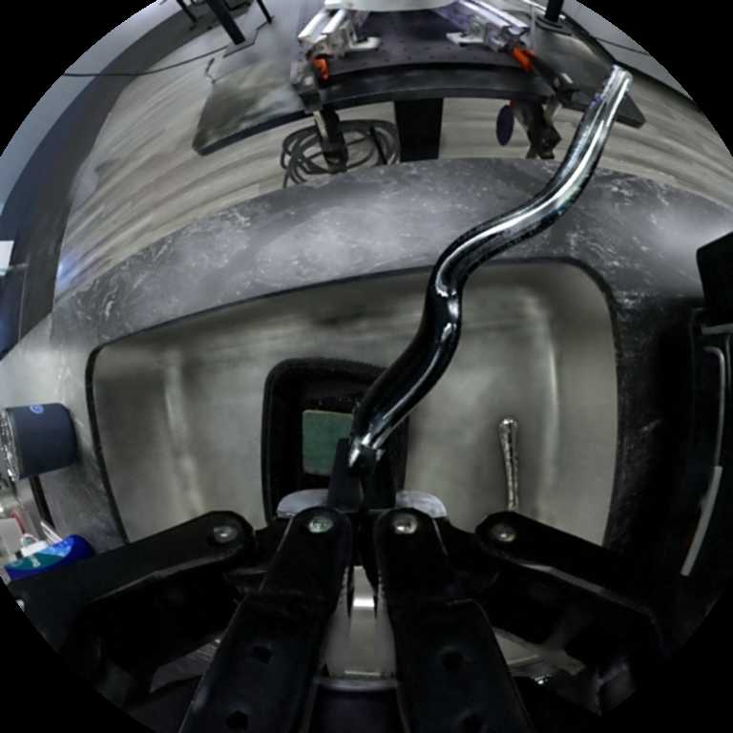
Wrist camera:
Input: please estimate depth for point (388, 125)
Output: 284 mm.
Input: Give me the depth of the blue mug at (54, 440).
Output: 198 mm.
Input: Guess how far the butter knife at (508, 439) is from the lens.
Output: 289 mm.
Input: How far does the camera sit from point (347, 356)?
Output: 329 mm.
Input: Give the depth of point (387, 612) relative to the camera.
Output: 30 mm.
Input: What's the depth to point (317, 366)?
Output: 282 mm.
